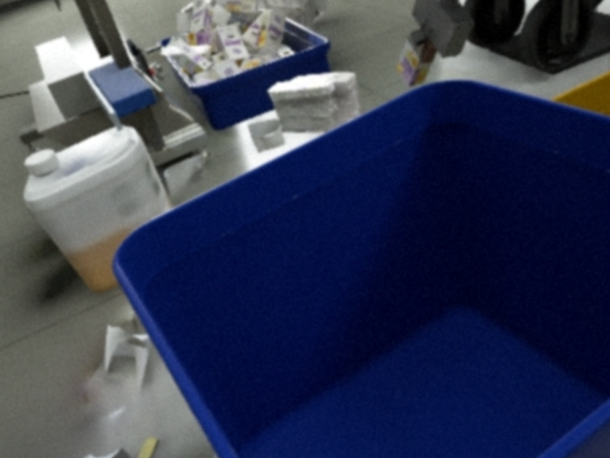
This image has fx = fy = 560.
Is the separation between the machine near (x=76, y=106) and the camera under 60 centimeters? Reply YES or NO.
NO
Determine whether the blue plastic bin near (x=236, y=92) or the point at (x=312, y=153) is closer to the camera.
The point at (x=312, y=153)
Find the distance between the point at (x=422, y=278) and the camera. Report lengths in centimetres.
80 centimeters
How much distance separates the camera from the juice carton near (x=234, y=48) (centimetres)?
180 centimeters
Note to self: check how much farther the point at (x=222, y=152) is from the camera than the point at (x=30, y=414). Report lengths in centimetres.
61 centimeters
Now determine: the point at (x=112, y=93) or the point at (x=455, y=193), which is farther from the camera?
The point at (x=112, y=93)
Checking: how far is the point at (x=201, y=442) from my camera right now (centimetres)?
78 centimeters
